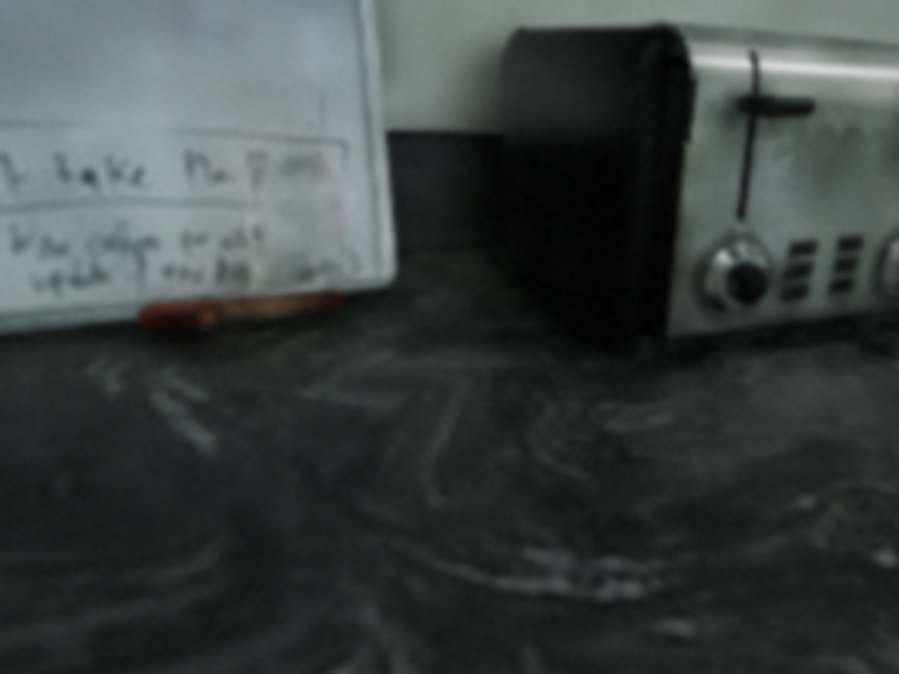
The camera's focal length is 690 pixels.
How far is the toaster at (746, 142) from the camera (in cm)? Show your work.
Actual size: about 17.9 cm
Opposite edges: (744, 30), (752, 338)
Size in pixels = sqrt((752 - 744)^2 + (338 - 30)^2) = 308 px
Depth = focal length * actual size / size in pixels = 690 * 17.9 / 308 = 40.1 cm
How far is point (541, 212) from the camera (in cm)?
49.7
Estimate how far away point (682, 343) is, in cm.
40.0
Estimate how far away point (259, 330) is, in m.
0.41
